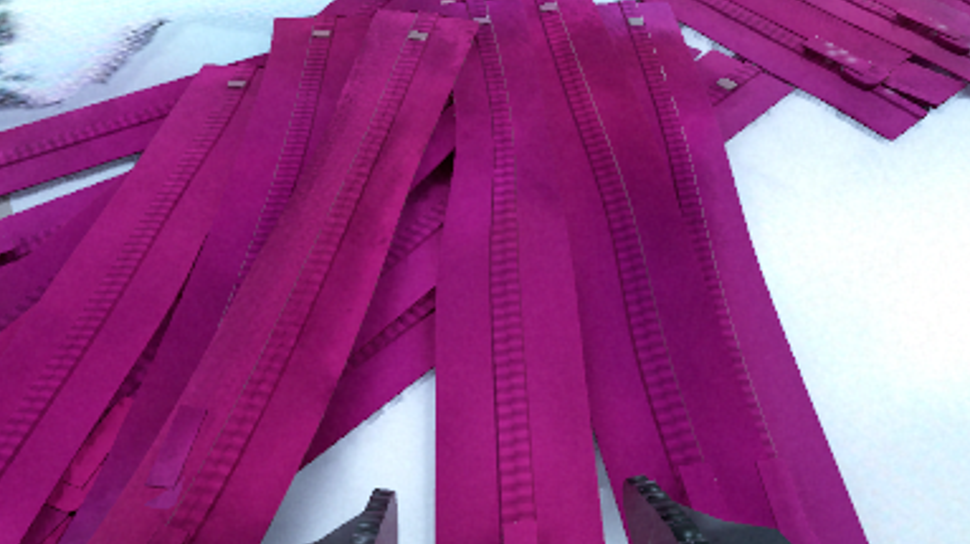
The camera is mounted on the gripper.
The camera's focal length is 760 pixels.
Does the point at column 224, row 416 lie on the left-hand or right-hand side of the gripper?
left

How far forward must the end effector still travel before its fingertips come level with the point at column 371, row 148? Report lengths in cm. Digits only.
7.7

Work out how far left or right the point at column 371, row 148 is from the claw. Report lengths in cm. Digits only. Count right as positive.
-3.2

